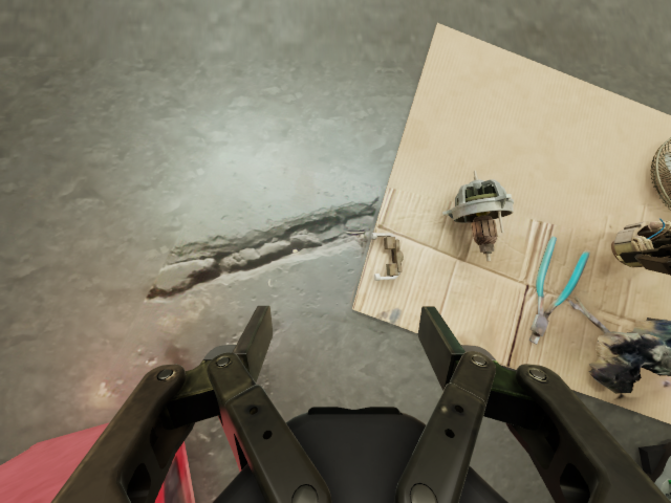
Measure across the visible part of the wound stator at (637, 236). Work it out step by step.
Physical size ≈ 6.9 cm
Opposite edges: (625, 226), (653, 248)
Size in pixels = √((653 - 625)² + (248 - 226)²) = 36 px
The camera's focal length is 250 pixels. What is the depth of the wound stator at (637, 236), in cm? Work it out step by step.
Distance from the camera = focal length × physical size / size in pixels = 250 × 6.9 / 36 = 47.9 cm
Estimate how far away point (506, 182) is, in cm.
57.6
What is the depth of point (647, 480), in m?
0.061
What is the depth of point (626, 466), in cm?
6.4
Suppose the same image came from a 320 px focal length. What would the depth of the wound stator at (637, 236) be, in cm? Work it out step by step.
Distance from the camera = focal length × physical size / size in pixels = 320 × 6.9 / 36 = 61.3 cm
